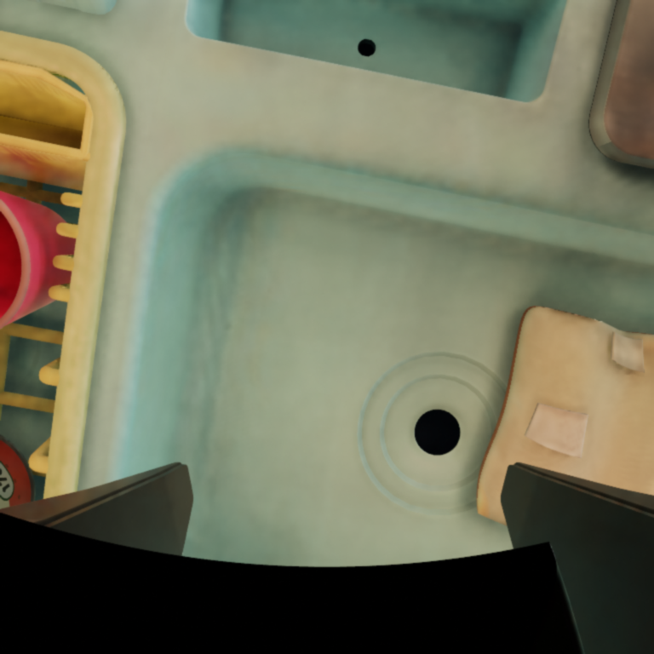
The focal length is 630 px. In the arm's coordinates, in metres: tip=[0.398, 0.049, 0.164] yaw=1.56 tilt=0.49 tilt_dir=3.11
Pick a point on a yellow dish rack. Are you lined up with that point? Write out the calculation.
Yellow dish rack: at (69, 126)
Where the gripper would land: (335, 376)
Offset right in the picture: about -0.083 m
Offset up in the picture: about 0.085 m
Picture right, in the arm's axes = (cos(yaw), sin(yaw)) = (cos(1.56), sin(1.56)) = (0.011, 1.000)
Picture up, in the arm's axes = (-sin(yaw), cos(yaw)) = (-1.000, 0.011)
Move = offset right * picture right + offset up * picture up = -0.083 * (0.011, 1.000) + 0.085 * (-1.000, 0.011) = (-0.086, -0.082) m
New position = tip + move = (0.398, 0.049) + (-0.086, -0.082) = (0.312, -0.033) m
Length of the move = sqrt((-0.086)^2 + (-0.082)^2) = 0.119 m
Lined up (within 0.02 m)? 0.119 >= 0.02, so no
